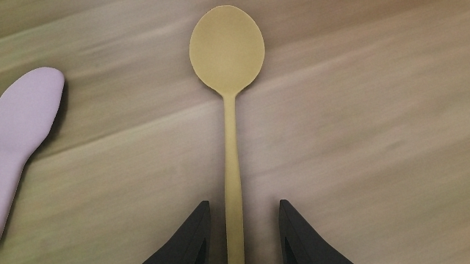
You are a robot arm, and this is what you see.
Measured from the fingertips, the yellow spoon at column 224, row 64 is 0.08 meters away.
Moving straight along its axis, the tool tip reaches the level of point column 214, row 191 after 0.02 meters.
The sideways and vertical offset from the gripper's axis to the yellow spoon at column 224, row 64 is 0.01 meters to the left and 0.05 meters up.
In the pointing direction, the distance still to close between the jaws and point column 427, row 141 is 0.04 meters.
